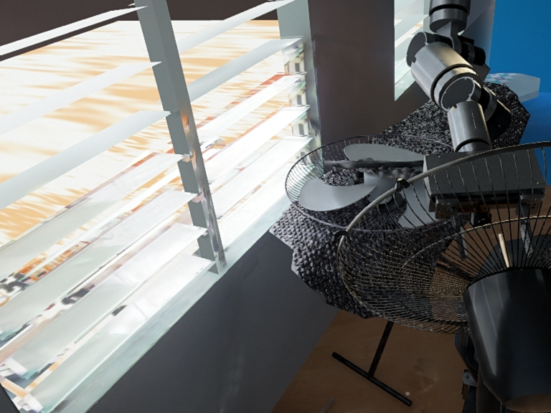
Compare the depth of the point at [501, 93] and the point at [290, 236]; which is closer to the camera?
the point at [290, 236]

distance from camera to the dark grey lumpy mass at pixel [382, 171], in centimetres?
roughly 105.0 centimetres

Need depth of the point at [539, 253] from the camera. Answer in centimetres.
roughly 147.4 centimetres

Check whether the distance from the camera to the point at [420, 40] is below 50 centimetres.
no

What depth would a depth sensor at the camera report for the point at [314, 231], in centimetres?
roughly 105.8 centimetres

How far into the scene is the point at [526, 114], counting from the camera, in centimetres?
roughly 145.4 centimetres

Check whether the distance from the camera to the point at [497, 383] is below 33 centimetres.
no

